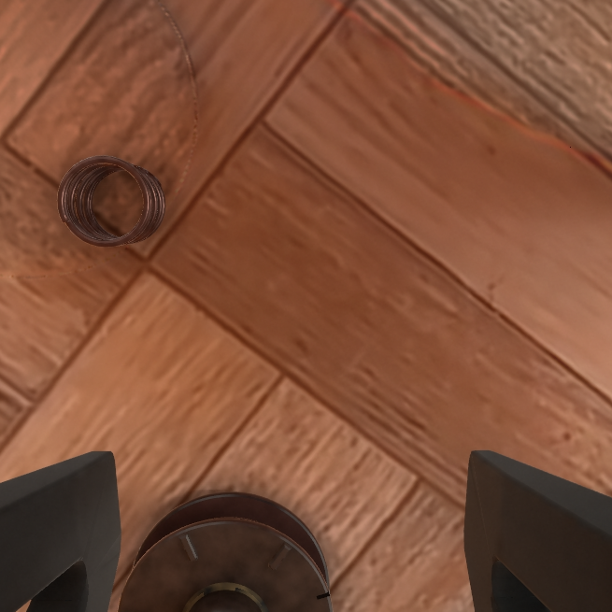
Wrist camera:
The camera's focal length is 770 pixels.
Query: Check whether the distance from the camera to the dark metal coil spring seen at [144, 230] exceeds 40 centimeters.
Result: no
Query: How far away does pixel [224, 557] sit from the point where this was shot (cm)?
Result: Pixel [224, 557] sits 19.9 centimeters from the camera.
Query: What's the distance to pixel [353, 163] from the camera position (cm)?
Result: The depth at pixel [353, 163] is 21.3 centimeters.
